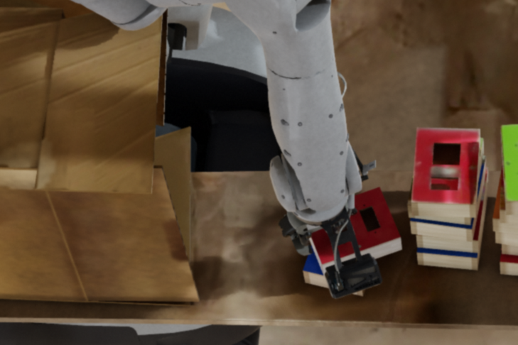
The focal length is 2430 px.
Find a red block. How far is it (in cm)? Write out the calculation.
Pixel: (448, 162)
Edge pixels: (443, 216), (448, 128)
Size in pixels = sqrt((448 - 443)**2 + (216 - 128)**2) = 88 px
Actual size ~ 11.7 cm
Depth = focal length * actual size / size in pixels = 2430 * 11.7 / 88 = 323.1 cm
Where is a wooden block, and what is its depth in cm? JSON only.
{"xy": [462, 232], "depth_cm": 320.6}
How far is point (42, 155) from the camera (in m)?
3.028
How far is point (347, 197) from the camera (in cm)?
307.4
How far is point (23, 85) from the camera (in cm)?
308.5
